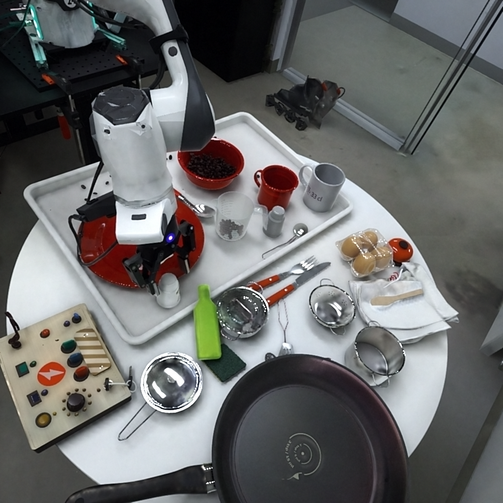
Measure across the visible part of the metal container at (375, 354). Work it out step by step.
True span ≈ 9.4 cm
Edge pixels: (354, 339), (398, 372)
Span in the image = √((398 − 354)² + (372 − 339)²) = 55 px
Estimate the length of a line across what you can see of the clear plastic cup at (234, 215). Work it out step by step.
True span ≈ 11.6 cm
Edge pixels: (216, 219), (267, 209)
Span in the image = √((267 − 216)² + (219 − 209)²) = 52 px
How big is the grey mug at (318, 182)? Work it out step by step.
True span ≈ 11.8 cm
Edge pixels: (306, 206), (328, 163)
Span in the image = √((328 − 306)² + (206 − 163)²) = 48 px
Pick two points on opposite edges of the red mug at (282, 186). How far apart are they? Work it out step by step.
True span ≈ 9.3 cm
Edge pixels: (259, 189), (298, 185)
Span in the image = √((298 − 259)² + (189 − 185)²) = 39 px
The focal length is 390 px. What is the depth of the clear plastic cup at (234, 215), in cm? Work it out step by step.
Distance from the camera = focal length × true span ÷ span in the image = 390 × 11.6 ÷ 52 = 87.0 cm
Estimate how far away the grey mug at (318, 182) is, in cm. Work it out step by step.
Distance from the camera = focal length × true span ÷ span in the image = 390 × 11.8 ÷ 48 = 95.9 cm
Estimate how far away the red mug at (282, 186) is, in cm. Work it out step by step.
Distance from the camera = focal length × true span ÷ span in the image = 390 × 9.3 ÷ 39 = 93.0 cm
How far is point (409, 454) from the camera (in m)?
0.685
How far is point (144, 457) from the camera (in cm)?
61.0
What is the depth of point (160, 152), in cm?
53.7
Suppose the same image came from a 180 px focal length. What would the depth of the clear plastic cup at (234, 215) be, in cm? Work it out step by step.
Distance from the camera = focal length × true span ÷ span in the image = 180 × 11.6 ÷ 52 = 40.2 cm
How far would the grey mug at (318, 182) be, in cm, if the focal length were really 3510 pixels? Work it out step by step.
Distance from the camera = focal length × true span ÷ span in the image = 3510 × 11.8 ÷ 48 = 862.9 cm
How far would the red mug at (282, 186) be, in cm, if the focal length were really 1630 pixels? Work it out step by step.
Distance from the camera = focal length × true span ÷ span in the image = 1630 × 9.3 ÷ 39 = 388.7 cm
